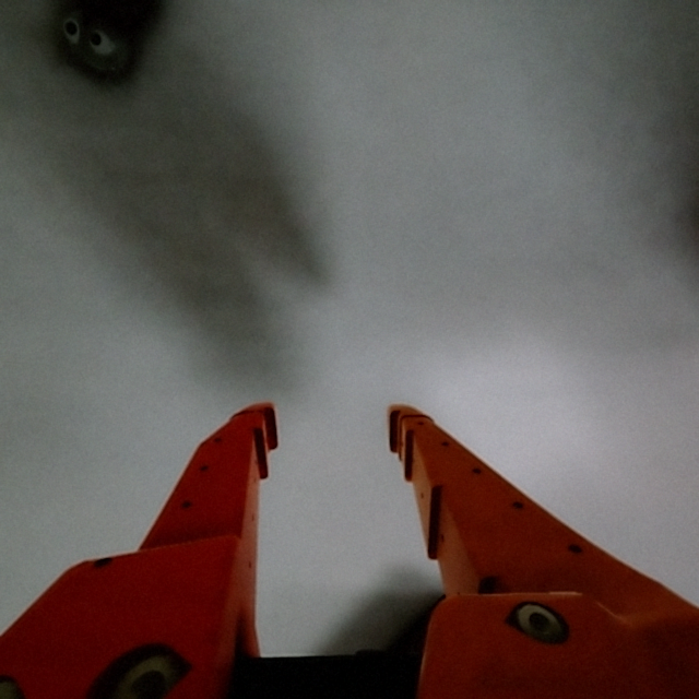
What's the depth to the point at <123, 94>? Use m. 0.116 metres
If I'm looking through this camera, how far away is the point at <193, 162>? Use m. 0.123 metres
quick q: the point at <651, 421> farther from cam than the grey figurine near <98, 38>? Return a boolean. true
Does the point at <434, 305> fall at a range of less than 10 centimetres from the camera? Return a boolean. false
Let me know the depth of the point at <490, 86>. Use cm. 11.4 centimetres
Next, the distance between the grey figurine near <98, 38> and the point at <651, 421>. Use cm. 23.0 centimetres
